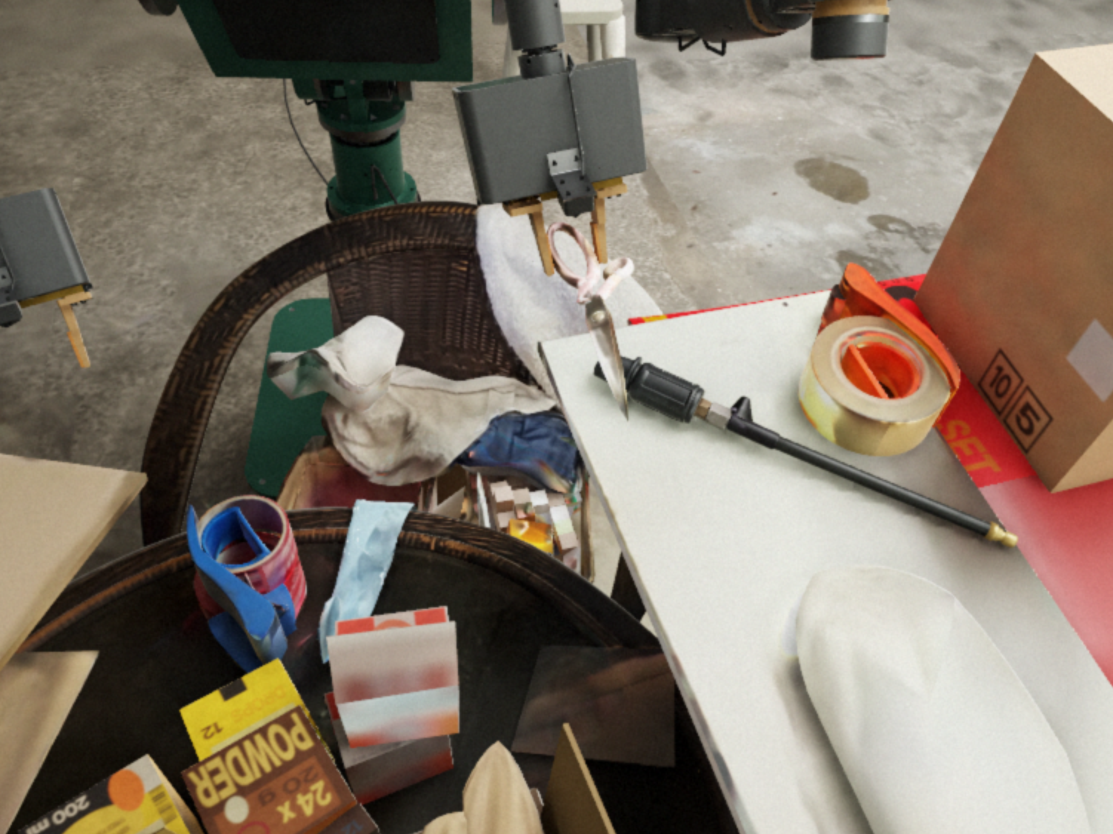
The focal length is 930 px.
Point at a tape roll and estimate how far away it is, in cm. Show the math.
Location: (860, 329)
Edges: (813, 427), (917, 318)
Size in pixels = √((917 - 813)² + (427 - 318)²) = 151 px
True size ≈ 14.2 cm
Distance = focal length · true size / size in pixels = 930 · 14.2 / 151 = 87.5 cm
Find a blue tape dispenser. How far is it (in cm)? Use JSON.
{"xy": [258, 609], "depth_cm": 82.0}
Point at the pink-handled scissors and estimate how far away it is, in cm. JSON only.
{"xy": [606, 348], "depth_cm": 71.5}
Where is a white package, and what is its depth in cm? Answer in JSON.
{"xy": [906, 707], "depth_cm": 62.3}
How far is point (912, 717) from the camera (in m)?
0.619
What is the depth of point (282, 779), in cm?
68.7
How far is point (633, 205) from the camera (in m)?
2.612
